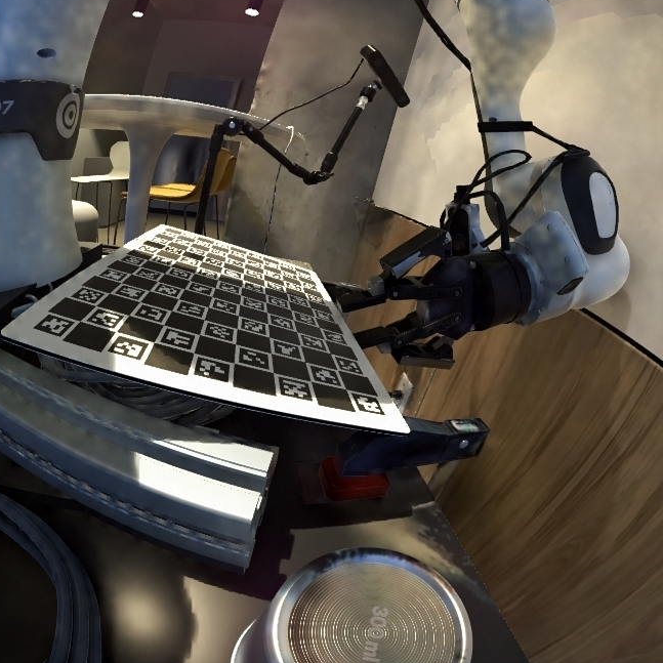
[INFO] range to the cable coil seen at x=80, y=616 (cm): 7
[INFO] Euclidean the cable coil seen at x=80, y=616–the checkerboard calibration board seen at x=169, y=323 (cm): 14
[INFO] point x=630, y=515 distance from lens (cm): 25
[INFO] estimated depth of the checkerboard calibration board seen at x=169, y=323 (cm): 17
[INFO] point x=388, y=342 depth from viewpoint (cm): 30
